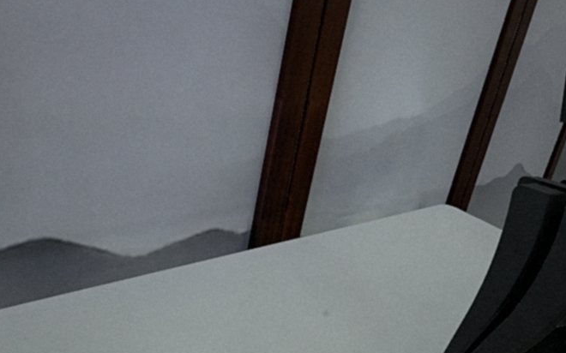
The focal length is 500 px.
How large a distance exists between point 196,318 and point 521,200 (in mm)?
332

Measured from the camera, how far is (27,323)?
41.4 centimetres

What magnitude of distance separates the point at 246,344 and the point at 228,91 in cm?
28.6

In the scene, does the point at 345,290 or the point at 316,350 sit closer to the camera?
the point at 316,350

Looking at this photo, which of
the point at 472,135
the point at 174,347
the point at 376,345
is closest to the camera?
the point at 174,347

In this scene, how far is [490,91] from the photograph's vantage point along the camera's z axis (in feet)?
3.112

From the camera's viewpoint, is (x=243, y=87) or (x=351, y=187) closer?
(x=243, y=87)

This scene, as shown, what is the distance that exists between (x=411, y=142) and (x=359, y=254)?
313mm

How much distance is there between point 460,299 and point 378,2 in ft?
1.332

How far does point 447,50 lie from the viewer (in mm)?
824

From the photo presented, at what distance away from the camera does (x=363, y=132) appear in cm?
76.4

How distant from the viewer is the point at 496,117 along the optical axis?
1.011 meters

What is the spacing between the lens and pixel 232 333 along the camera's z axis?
1.443 ft

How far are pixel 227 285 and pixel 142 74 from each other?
0.226 m

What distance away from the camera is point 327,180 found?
753 millimetres

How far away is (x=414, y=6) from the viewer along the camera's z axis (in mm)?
729

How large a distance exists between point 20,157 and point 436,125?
666 mm

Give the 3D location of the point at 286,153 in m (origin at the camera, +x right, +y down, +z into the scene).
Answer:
(0.006, -0.030, 0.660)

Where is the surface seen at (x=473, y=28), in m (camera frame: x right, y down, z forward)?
(0.334, -0.259, 0.851)

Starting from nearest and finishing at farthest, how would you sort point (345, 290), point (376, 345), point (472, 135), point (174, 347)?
point (174, 347), point (376, 345), point (345, 290), point (472, 135)

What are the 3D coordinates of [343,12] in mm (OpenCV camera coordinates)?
(77, -206, 629)

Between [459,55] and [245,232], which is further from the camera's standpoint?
[459,55]

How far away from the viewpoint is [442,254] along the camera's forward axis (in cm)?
66.8
